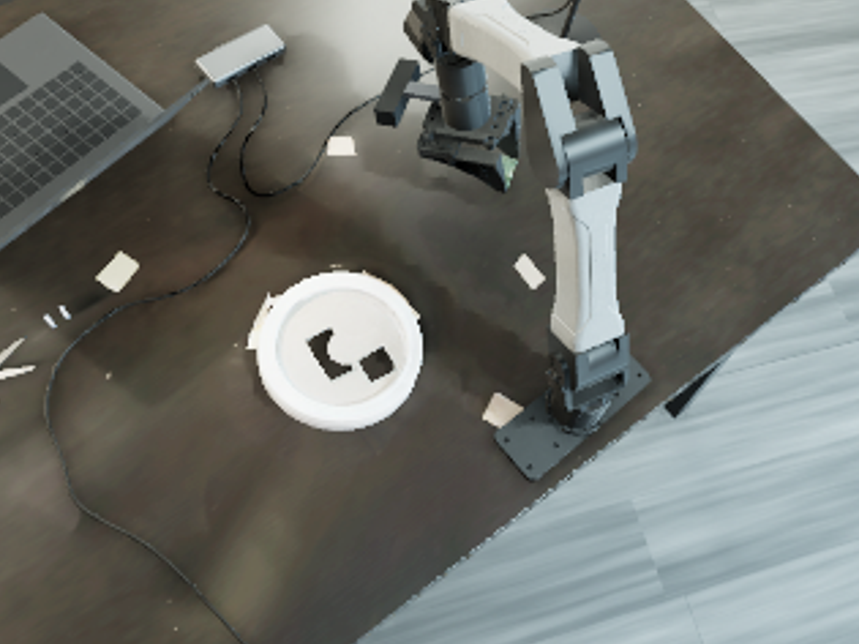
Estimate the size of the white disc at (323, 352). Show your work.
Real size ≈ 18.0 cm
Opposite edges: (259, 352), (422, 352)
Apparent size = 422 - 259 = 163 px
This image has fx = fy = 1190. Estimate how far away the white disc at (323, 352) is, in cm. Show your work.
Depth = focal length * real size / apparent size = 1190 * 18.0 / 163 = 131.4 cm
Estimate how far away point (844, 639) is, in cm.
207.0
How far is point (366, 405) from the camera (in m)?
1.306
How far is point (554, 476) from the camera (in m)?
1.336
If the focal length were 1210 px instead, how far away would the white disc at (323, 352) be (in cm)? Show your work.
Depth = focal length * real size / apparent size = 1210 * 18.0 / 163 = 133.6 cm
